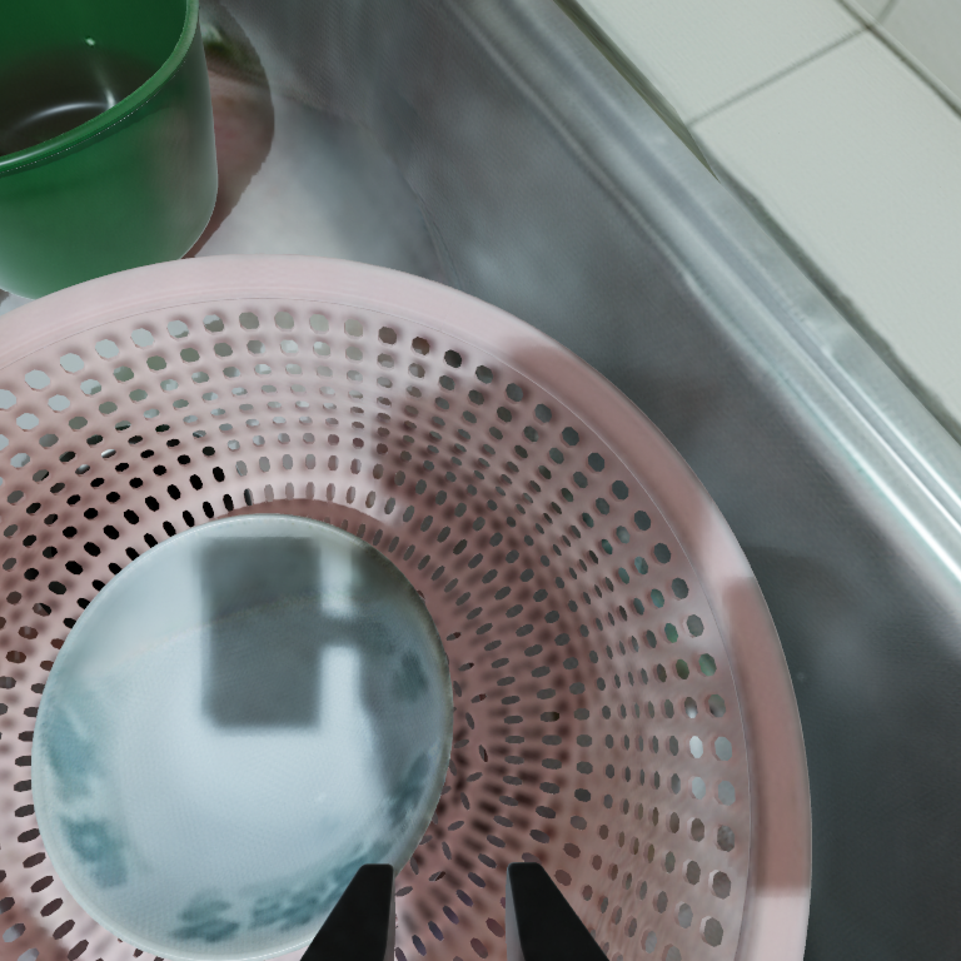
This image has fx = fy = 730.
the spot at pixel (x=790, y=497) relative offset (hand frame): right by 4 in / up by 1 in / forward by 5 in
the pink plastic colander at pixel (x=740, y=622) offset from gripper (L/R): right by 3 in
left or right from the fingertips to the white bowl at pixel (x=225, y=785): left
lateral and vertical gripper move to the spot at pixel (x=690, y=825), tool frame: right by 3 in / down by 3 in
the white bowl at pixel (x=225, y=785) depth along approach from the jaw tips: 6 in
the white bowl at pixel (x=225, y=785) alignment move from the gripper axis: left by 3 in / down by 4 in
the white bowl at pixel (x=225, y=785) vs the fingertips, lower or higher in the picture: higher
